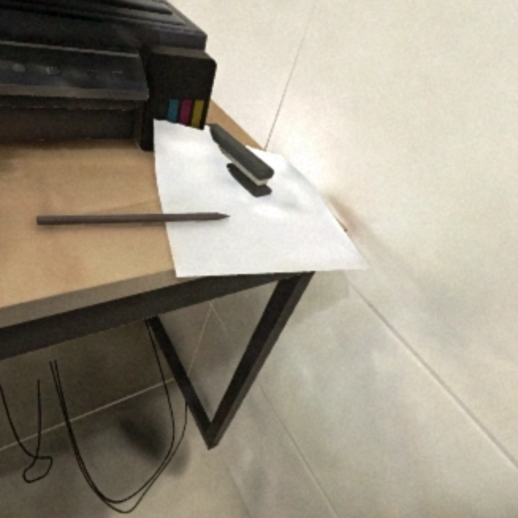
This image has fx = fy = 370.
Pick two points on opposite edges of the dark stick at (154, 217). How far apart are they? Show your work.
Real size ≈ 18.1 cm
Edge pixels: (36, 220), (229, 216)
Size in pixels = √((229 − 36)² + (220 − 216)²) = 193 px
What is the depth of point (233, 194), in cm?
44.1
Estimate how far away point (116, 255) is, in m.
0.327
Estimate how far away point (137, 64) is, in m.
0.397
